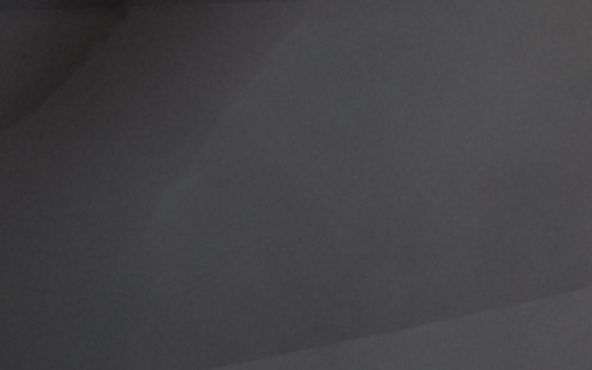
Q: distance from camera to point x=320, y=168?
A: 0.118 meters
Q: Tell me the distance between point x=459, y=274 and point x=447, y=215.
A: 0.009 meters
Q: What's the camera's distance to point x=459, y=274?
A: 0.115 meters
Q: Please tell me the depth of point x=121, y=313 as seen from the camera.
A: 0.111 meters
Q: How far do you reckon point x=188, y=196 is from point x=144, y=229?
A: 0.008 meters
Q: I'd like the distance from the camera to point x=447, y=215.
A: 0.117 meters
